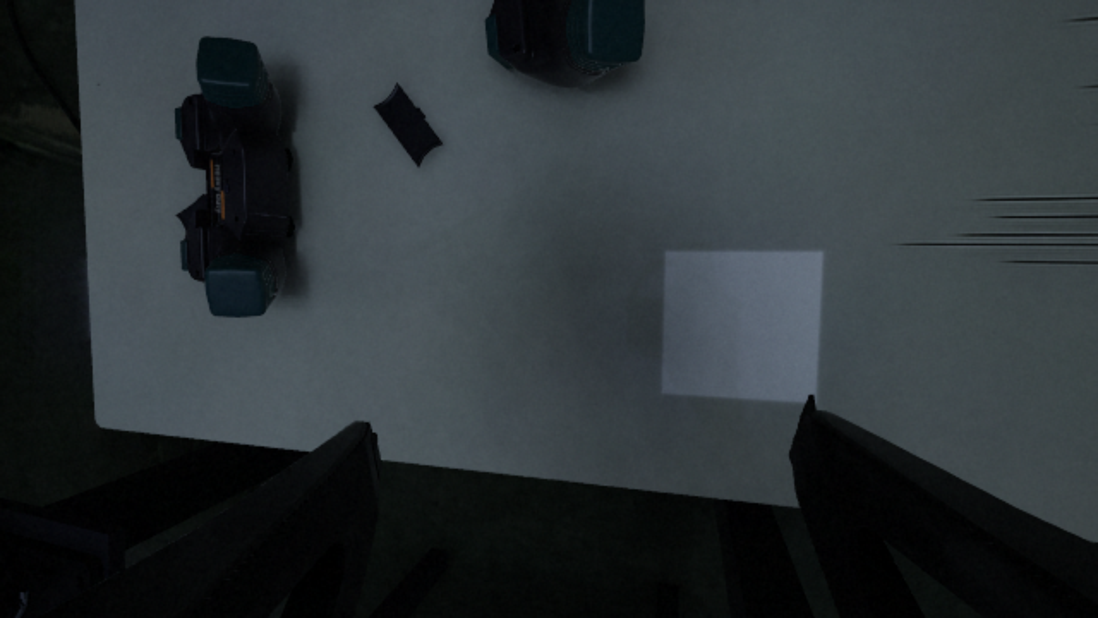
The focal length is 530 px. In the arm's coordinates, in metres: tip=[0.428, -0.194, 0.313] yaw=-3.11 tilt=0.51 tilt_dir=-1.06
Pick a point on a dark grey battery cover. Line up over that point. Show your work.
Dark grey battery cover: at (393, 112)
Going straight down, the gripper lands at: (653, 323)
Error right in the image ≈ -0.164 m
Error up in the image ≈ 0.131 m
Image right, in the arm's axes = (cos(yaw), sin(yaw)) = (cos(-3.11), sin(-3.11)) = (-1.000, -0.032)
Image up, in the arm's axes = (-sin(yaw), cos(yaw)) = (0.032, -1.000)
Move = error right * image right + error up * image up = -0.164 * (-1.000, -0.032) + 0.131 * (0.032, -1.000) = (0.168, -0.126) m
Goal = tip + move = (0.428, -0.194) + (0.168, -0.126) = (0.596, -0.320) m
Distance to move = sqrt(0.168^2 + (-0.126)^2) = 0.210 m
Already lined up (within 0.02 m)? 0.210 >= 0.02, so no
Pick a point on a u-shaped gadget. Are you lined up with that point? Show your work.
U-shaped gadget: at (246, 138)
Going straight down, the gripper lands at: (653, 323)
Error right in the image ≈ -0.244 m
Error up in the image ≈ 0.111 m
Image right, in the arm's axes = (cos(yaw), sin(yaw)) = (cos(-3.11), sin(-3.11)) = (-1.000, -0.032)
Image up, in the arm's axes = (-sin(yaw), cos(yaw)) = (0.032, -1.000)
Move = error right * image right + error up * image up = -0.244 * (-1.000, -0.032) + 0.111 * (0.032, -1.000) = (0.248, -0.103) m
Goal = tip + move = (0.428, -0.194) + (0.248, -0.103) = (0.676, -0.297) m
Distance to move = sqrt(0.248^2 + (-0.103)^2) = 0.269 m
Lined up (within 0.02 m)? 0.269 >= 0.02, so no
